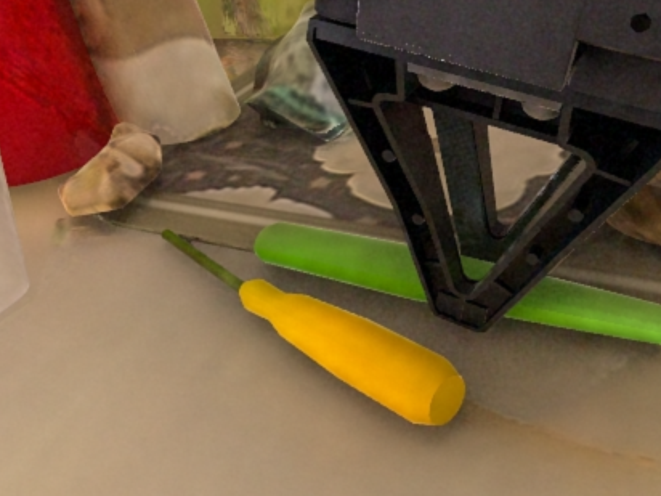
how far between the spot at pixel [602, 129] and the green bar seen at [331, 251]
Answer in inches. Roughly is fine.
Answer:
3 inches
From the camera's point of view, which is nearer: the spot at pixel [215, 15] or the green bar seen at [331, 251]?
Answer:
The green bar seen at [331, 251]
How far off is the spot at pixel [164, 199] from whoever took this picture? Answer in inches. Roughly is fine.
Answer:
10 inches
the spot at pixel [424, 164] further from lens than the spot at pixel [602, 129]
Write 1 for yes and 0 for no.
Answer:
1
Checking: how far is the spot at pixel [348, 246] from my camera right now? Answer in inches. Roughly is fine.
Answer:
8 inches
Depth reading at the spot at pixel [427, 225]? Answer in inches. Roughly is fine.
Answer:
7 inches
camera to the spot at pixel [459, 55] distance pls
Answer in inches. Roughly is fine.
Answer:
4 inches
